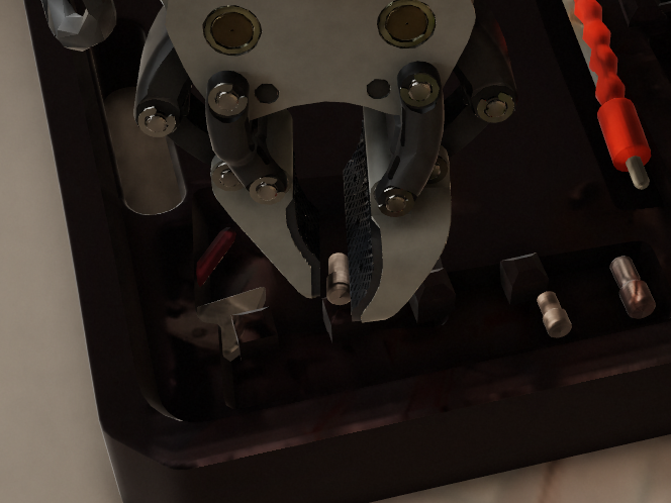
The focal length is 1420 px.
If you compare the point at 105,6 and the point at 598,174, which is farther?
the point at 598,174

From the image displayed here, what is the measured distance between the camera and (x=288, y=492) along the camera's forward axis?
1.364 ft

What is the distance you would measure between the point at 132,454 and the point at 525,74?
19.9cm

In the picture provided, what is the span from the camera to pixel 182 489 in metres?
0.40

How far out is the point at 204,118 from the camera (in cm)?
35.6

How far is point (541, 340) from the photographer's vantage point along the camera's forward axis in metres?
0.43

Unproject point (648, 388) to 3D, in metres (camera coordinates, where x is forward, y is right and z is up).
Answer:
(0.420, 0.093, -0.041)

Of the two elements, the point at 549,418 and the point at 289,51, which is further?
the point at 549,418

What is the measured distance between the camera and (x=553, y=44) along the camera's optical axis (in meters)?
0.52

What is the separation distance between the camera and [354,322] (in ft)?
1.41

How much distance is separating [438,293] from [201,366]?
0.248ft

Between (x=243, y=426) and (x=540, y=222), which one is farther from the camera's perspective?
(x=540, y=222)

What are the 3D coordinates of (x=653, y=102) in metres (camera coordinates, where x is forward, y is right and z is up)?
(0.488, 0.110, 0.051)

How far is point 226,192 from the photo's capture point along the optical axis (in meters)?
0.36

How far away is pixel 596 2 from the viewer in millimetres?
516

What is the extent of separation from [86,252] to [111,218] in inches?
0.67

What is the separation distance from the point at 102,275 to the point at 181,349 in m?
0.03
